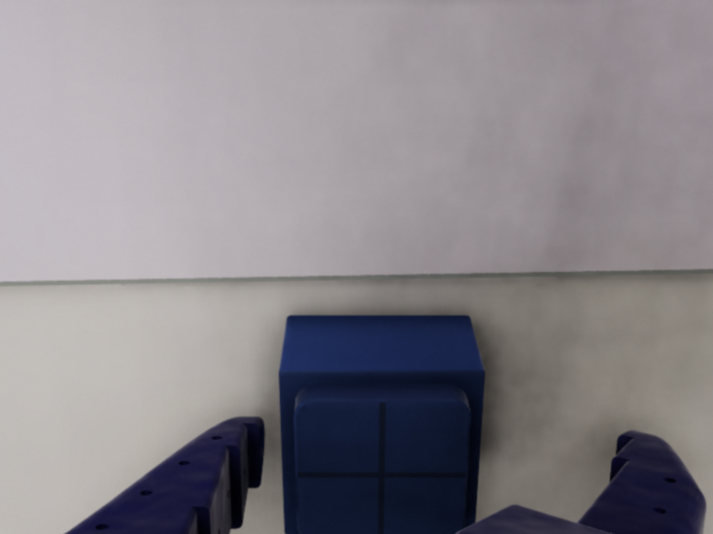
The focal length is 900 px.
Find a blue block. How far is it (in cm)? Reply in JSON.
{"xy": [388, 453], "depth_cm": 13.6}
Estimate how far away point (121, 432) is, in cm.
16.4
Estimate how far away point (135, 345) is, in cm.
15.7
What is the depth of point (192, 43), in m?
0.134
